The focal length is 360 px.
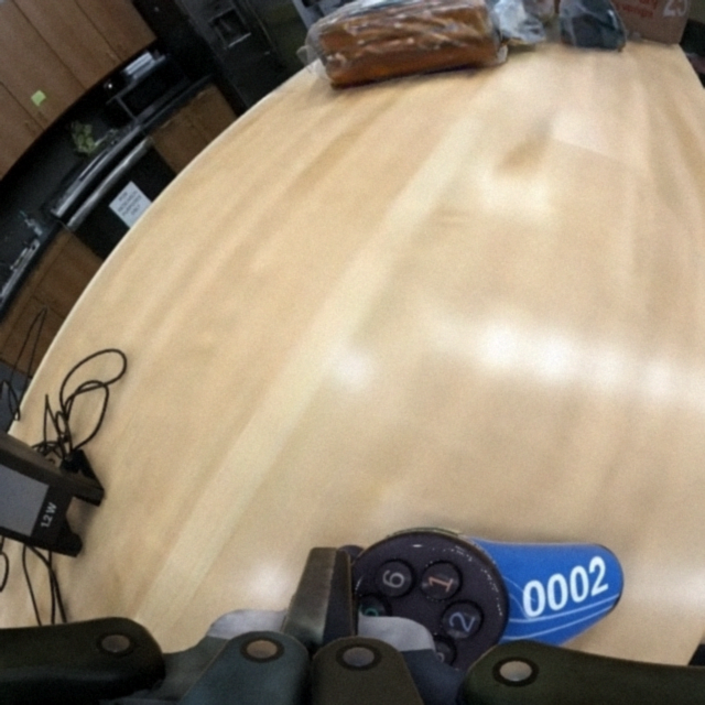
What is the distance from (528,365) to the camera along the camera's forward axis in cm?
13.8

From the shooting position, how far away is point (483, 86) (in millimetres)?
258

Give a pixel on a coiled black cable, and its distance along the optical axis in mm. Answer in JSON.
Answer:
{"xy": [44, 453], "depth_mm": 227}

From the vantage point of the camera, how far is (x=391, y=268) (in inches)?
7.40

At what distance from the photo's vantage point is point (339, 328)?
0.595ft

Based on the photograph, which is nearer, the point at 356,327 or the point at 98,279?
the point at 356,327

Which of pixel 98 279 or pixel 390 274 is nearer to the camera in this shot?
pixel 390 274

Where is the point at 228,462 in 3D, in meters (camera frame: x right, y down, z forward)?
(-0.063, 0.056, 0.168)

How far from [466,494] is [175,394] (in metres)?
0.176

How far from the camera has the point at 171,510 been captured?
167mm

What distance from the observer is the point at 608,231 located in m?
0.149

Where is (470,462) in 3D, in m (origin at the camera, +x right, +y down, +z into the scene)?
(0.046, 0.043, 0.129)

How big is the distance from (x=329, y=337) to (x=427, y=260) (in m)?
0.066

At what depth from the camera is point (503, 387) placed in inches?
5.42

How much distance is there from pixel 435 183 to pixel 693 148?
217mm

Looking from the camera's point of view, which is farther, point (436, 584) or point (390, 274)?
point (390, 274)

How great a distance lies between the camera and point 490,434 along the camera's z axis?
0.131 metres

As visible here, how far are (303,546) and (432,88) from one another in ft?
1.275
